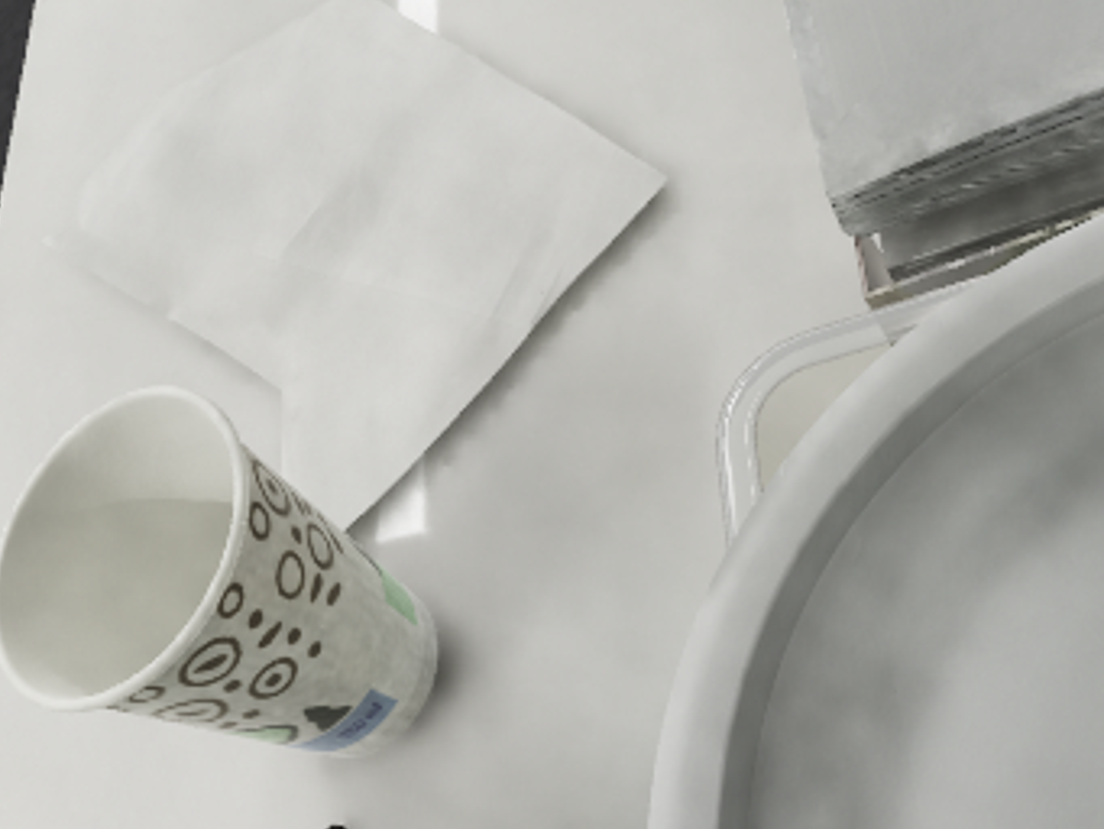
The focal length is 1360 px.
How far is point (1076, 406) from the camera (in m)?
0.236
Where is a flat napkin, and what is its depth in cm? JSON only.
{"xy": [435, 176], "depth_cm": 50.3}
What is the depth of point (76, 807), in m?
0.487
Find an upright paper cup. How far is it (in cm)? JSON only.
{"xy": [247, 629], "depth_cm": 34.5}
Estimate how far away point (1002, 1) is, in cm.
26.1
